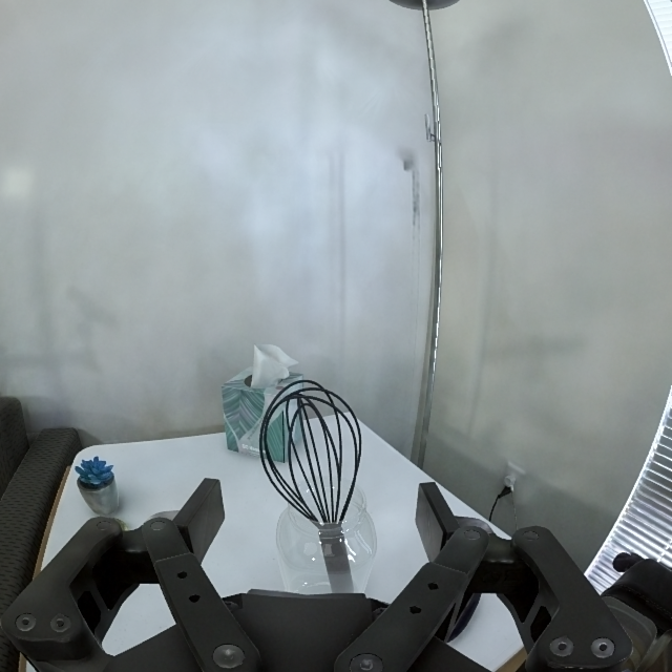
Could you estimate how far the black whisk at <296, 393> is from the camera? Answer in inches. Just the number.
8

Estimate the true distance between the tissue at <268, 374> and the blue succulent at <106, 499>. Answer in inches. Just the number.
13

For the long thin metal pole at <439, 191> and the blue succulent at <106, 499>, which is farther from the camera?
long thin metal pole

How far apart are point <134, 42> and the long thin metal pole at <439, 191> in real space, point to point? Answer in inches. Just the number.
33

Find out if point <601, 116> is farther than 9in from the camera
yes

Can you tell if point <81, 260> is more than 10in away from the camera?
yes

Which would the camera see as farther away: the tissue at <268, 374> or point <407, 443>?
point <407, 443>

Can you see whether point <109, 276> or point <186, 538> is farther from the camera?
point <109, 276>

